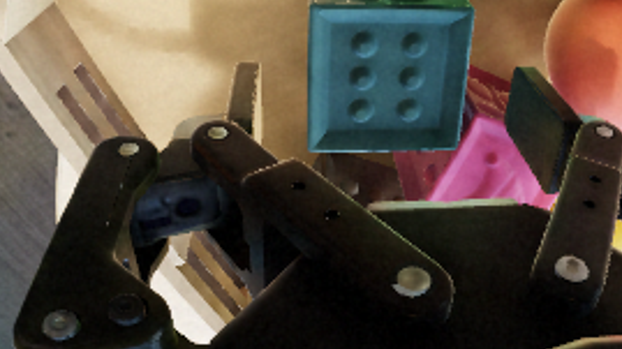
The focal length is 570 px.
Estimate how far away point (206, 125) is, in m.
0.12
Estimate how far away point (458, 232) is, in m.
0.10
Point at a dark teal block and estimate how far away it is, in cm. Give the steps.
Location: (389, 77)
Endpoints: (308, 57), (469, 57)
Size in the image = 469 - 308 = 161 px
True size ≈ 5.4 cm
Distance from the camera = focal length · true size / size in the image = 570 · 5.4 / 161 = 19.1 cm
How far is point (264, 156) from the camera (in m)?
0.11
